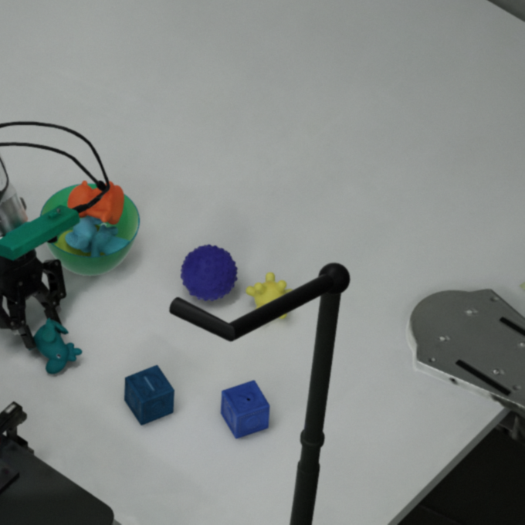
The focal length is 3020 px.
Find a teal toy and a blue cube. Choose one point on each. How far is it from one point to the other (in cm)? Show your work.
Teal toy: at (57, 363), depth ~ 446.6 cm
Blue cube: at (245, 414), depth ~ 436.6 cm
Gap across the image ~ 28.3 cm
Depth gap = 446.6 - 436.6 = 10.0 cm
Total distance = sqrt(gap across the image**2 + depth gap**2) = sqrt(28.3**2 + 10.0**2) = 30.0 cm
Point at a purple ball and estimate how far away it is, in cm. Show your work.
Location: (201, 277)
Edges: (193, 250), (224, 295)
Size in the image = sqrt((224 - 193)**2 + (295 - 250)**2) = 55 px
Actual size ~ 8.1 cm
Distance = focal length * actual size / size in the image = 3020 * 8.1 / 55 = 444.8 cm
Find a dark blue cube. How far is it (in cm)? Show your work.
Location: (154, 385)
Edges: (139, 371), (158, 418)
Size in the image = sqrt((158 - 139)**2 + (418 - 371)**2) = 51 px
Actual size ~ 7.4 cm
Distance = focal length * actual size / size in the image = 3020 * 7.4 / 51 = 438.2 cm
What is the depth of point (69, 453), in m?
4.380
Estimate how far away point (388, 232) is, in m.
4.679
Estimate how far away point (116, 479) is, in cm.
435.0
